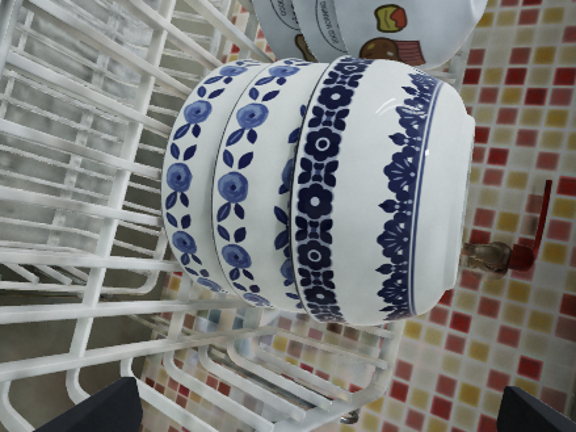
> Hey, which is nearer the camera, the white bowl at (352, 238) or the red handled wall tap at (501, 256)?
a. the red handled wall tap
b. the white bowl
b.
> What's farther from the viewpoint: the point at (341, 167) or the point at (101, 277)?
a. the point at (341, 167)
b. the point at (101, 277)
b.
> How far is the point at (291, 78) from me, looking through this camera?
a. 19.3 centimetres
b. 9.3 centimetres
a.
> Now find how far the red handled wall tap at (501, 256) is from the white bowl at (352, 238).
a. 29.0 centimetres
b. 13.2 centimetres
a.
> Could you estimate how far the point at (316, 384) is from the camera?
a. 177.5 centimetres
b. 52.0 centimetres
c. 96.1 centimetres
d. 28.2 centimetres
d.
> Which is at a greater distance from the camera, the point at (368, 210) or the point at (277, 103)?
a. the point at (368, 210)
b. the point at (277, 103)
b.
